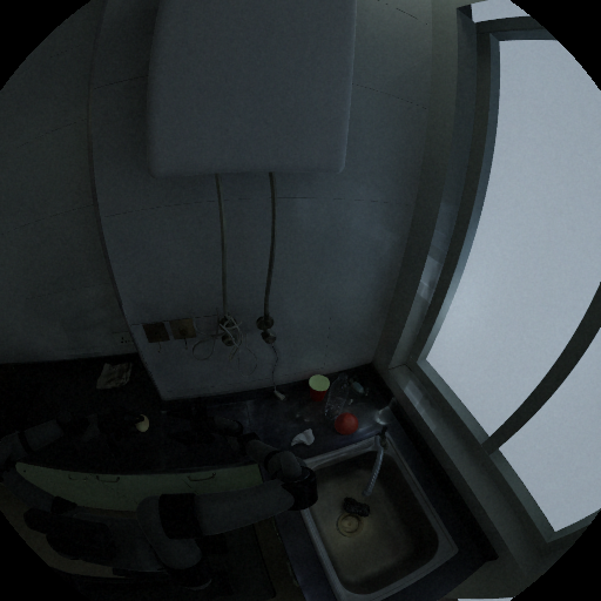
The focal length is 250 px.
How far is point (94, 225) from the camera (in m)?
0.636
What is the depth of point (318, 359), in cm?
88.9
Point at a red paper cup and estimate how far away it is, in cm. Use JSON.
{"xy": [316, 391], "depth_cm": 85.0}
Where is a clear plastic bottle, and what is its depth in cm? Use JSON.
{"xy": [339, 391], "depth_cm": 73.3}
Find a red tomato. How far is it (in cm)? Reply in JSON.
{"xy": [346, 423], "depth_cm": 75.2}
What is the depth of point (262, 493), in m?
0.342
